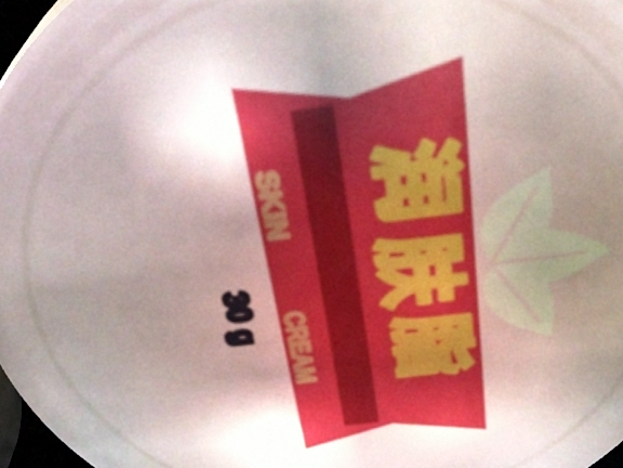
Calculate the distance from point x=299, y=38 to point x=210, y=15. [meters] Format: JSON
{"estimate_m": 0.008}
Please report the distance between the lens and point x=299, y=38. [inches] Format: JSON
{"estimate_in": 3.3}
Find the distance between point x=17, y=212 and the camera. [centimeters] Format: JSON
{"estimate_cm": 9.3}
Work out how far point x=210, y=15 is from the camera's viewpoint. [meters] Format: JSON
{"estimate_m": 0.083}
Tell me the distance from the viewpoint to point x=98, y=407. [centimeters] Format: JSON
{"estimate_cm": 10.7}
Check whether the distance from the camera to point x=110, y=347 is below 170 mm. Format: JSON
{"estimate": true}
